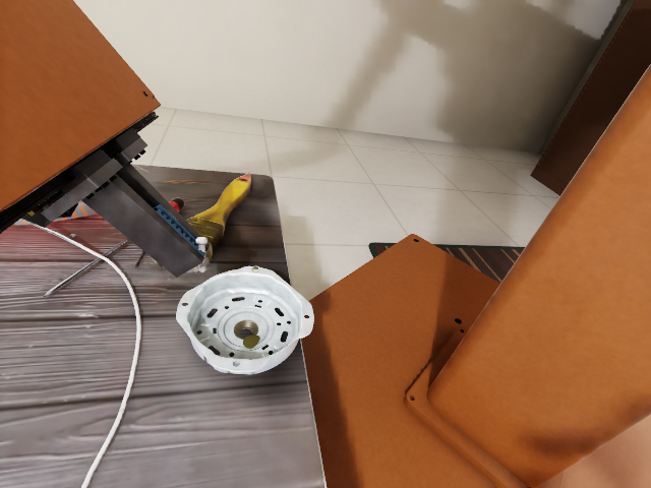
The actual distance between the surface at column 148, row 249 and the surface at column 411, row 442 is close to 0.349 meters.
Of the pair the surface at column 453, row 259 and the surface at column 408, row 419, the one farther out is the surface at column 453, row 259.
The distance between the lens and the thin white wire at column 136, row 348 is 0.240 meters.
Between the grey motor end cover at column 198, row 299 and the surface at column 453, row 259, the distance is 0.562 meters.
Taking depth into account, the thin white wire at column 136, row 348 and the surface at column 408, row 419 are 0.315 meters apart.
